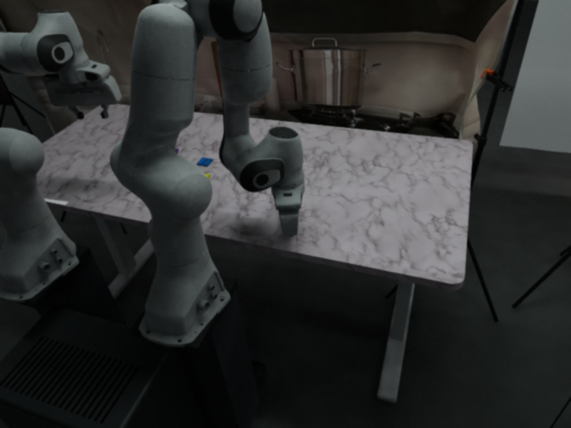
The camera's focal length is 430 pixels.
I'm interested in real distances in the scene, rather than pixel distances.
Judging from the image, how far is the spot at (317, 101) from the spot at (555, 370)? Roughly is fine.

1.4 meters

So how far away from us is the spot at (322, 201) in this picture? Roughly is fine.

1.3 meters

What's the distance to the spot at (317, 101) from the camera position? Roughly is fine.

1.7 meters

How much distance lies between the spot at (502, 331) and the spot at (497, 349), point to point? Roughly is fine.

0.1 meters

What's the distance to the spot at (442, 418) from the camera position? Roughly is fine.

1.5 meters

Report the depth value at the spot at (497, 349). Roughly is fine.

1.7 meters

